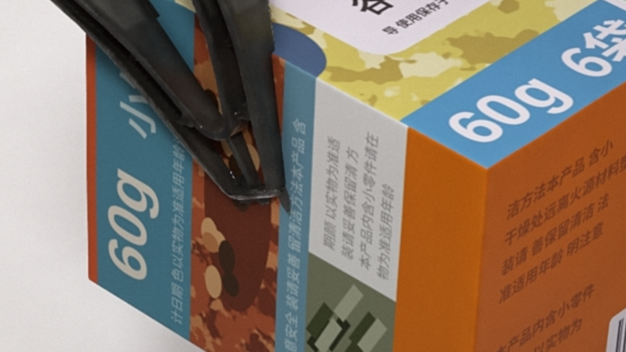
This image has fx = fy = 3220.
**From this vantage point, how far off is point (214,134)?**
55 cm

**How far from the camera would you say point (575,303) is?**
55 cm

**How far does the camera sit from point (110,68)?**
57 cm

**Seen from the camera, which is farther off, point (364,207) or point (95,349)?**
Point (95,349)

**Does point (43,282) appear deeper in the image than point (556,188)? (yes/no)**
Yes

**Estimate the true distance between point (95,349) and point (556,188).**
20 cm

